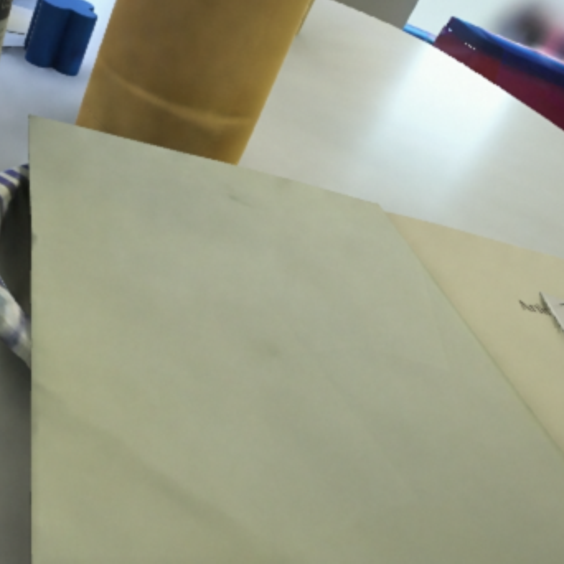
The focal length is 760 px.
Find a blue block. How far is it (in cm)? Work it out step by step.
Location: (70, 37)
Opposite edges: (29, 23), (88, 42)
Size in the image = sqrt((88 - 29)^2 + (42 - 23)^2) = 62 px
Actual size: about 4.1 cm
Depth = focal length * actual size / size in the image = 760 * 4.1 / 62 = 50.3 cm
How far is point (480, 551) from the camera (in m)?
0.200
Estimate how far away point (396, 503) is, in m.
0.204
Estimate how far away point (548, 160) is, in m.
0.811
